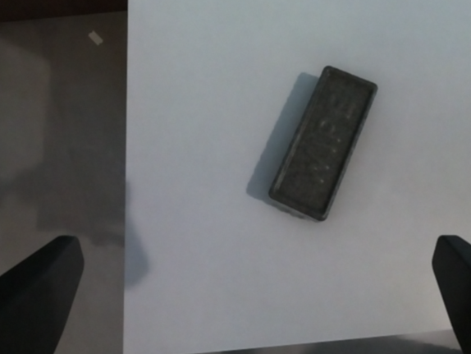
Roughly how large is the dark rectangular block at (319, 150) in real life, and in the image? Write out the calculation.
Real size ≈ 12.7 cm
Opposite edges: (294, 212), (351, 73)
Apparent size = √((351 - 294)² + (212 - 73)²) = 150 px
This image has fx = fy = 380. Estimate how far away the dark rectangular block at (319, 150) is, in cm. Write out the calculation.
Distance from the camera = focal length · real size / apparent size = 380 · 12.7 / 150 = 32.2 cm
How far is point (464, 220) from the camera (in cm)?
31.6
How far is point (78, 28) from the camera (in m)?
1.264
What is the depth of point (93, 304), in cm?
100.3
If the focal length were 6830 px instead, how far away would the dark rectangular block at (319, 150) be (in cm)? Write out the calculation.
Distance from the camera = focal length · real size / apparent size = 6830 · 12.7 / 150 = 578.3 cm
